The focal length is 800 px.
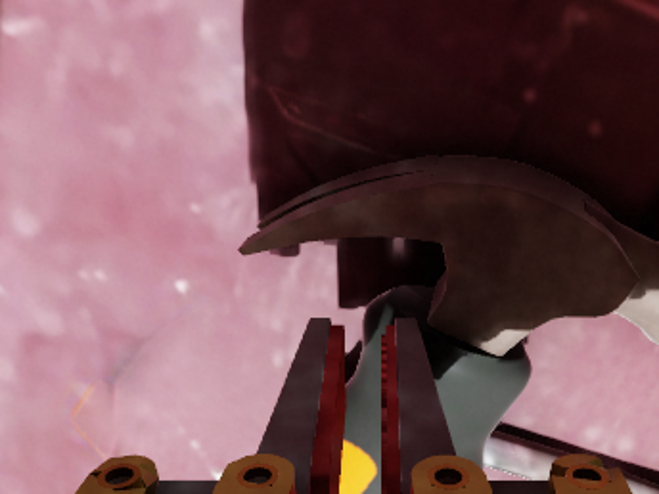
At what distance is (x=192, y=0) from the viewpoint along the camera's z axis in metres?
0.19

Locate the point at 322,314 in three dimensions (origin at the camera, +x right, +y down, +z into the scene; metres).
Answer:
(-0.001, 0.018, 0.214)

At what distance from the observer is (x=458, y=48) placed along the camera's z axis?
180 millimetres

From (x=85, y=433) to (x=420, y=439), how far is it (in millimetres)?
152

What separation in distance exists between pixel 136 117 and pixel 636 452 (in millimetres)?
157

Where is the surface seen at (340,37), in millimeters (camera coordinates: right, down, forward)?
(3, -48, 185)

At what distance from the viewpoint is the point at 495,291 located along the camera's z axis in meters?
0.17

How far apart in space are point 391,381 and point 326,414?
16mm

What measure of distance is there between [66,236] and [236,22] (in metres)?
0.08

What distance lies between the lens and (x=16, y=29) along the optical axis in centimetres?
20.3

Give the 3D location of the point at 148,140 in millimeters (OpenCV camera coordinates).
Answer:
(-45, -26, 206)

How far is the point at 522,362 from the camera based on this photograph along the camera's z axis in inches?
7.25

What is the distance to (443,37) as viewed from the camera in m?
0.18

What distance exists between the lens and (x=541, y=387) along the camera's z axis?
0.21 metres

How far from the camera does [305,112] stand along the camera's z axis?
0.636ft

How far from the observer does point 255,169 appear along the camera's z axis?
0.664 ft
